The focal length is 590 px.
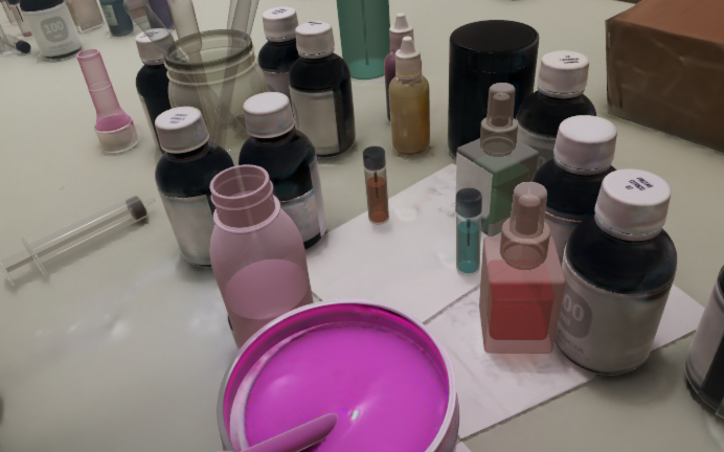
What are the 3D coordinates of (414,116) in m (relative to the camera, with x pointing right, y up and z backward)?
(0.040, 0.083, -0.451)

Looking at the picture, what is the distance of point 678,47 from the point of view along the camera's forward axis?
1.401 feet

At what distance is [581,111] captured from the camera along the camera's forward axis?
361 millimetres

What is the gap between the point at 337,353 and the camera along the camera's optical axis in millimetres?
256

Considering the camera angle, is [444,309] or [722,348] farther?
[444,309]

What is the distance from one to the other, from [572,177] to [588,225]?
0.115ft

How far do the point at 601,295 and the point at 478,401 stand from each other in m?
0.078

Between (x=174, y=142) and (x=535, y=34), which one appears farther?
(x=535, y=34)

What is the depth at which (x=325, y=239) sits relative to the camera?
0.399 metres

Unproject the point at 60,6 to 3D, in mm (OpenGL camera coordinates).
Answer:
(-350, 254, -676)

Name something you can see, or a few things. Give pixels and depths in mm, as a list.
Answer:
- dark bottle (614, 313): 270 mm
- open pink bottle (256, 262): 270 mm
- small pink funnel (93, 61): 475 mm

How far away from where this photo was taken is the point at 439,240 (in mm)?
389

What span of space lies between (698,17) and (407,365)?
0.364 m

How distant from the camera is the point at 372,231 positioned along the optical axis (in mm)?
401

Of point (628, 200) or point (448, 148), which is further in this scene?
point (448, 148)

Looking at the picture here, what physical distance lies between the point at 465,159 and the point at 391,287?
0.307 feet

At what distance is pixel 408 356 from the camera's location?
0.252 metres

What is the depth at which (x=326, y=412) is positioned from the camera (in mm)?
234
